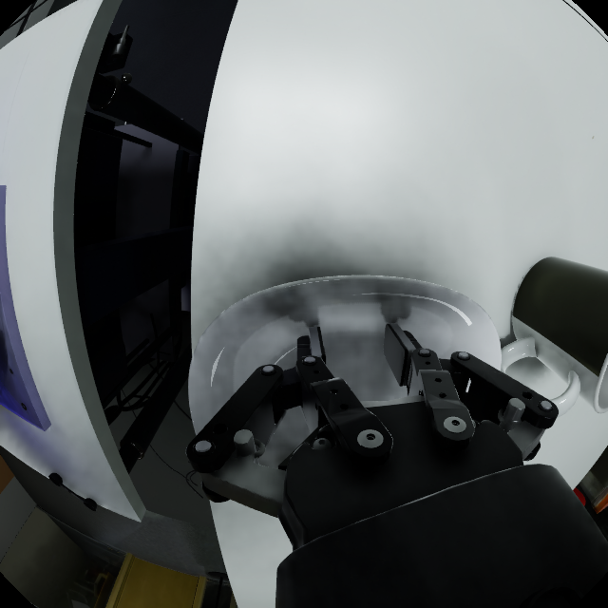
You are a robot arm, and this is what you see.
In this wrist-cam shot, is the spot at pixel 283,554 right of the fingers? no
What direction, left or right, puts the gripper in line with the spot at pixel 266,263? left
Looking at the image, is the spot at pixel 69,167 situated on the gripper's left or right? left
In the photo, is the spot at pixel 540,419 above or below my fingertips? below
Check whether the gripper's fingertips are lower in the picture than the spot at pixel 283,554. no
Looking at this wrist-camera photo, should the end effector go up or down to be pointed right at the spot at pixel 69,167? up
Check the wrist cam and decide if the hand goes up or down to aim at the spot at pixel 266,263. up
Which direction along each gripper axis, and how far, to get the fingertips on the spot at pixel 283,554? left: 6.0 cm, down: 38.4 cm, forward: 1.3 cm
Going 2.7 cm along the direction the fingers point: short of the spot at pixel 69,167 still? no
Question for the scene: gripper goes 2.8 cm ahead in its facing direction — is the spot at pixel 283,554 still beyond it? no
